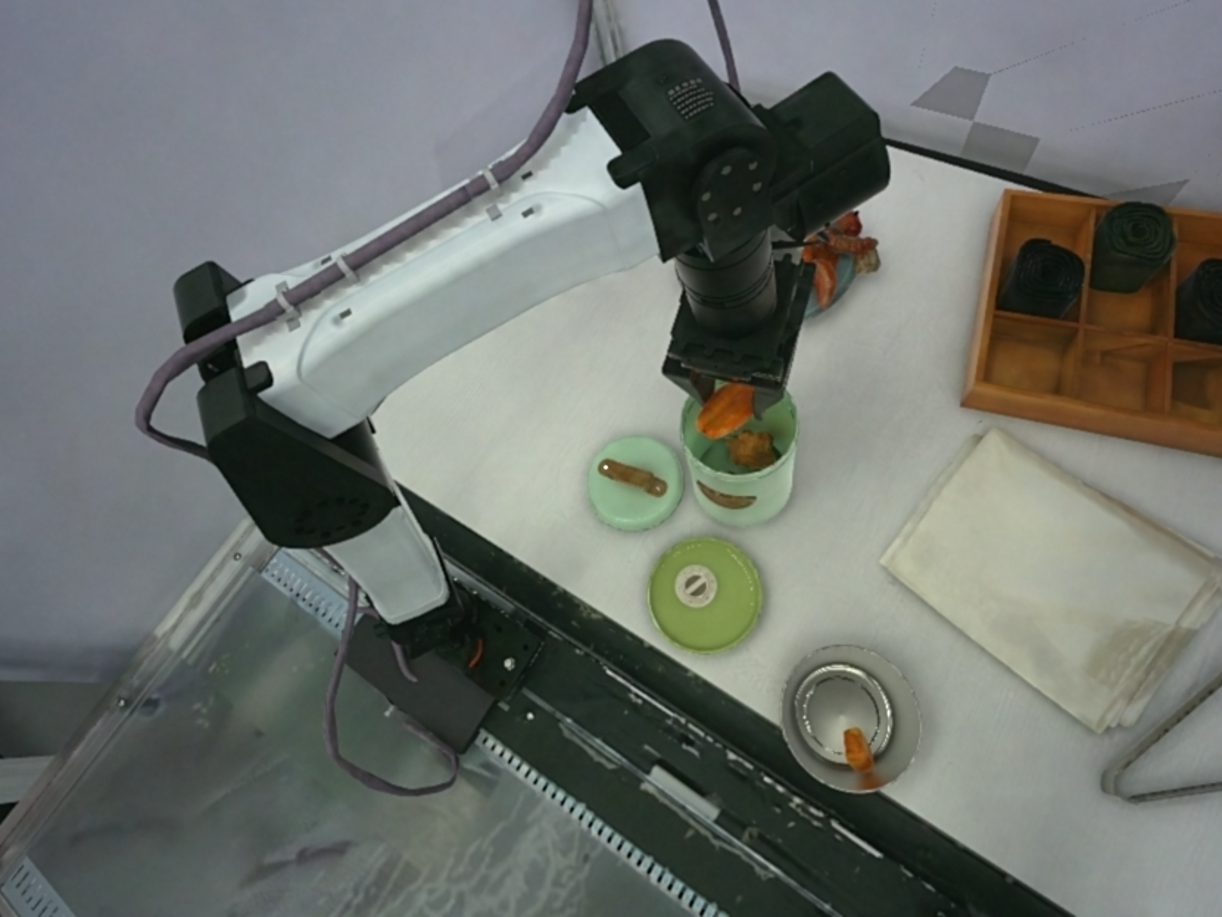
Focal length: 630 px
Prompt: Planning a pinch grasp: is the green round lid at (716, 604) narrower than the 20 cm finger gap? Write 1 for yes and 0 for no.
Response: 1

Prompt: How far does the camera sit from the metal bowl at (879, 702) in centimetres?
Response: 58.6

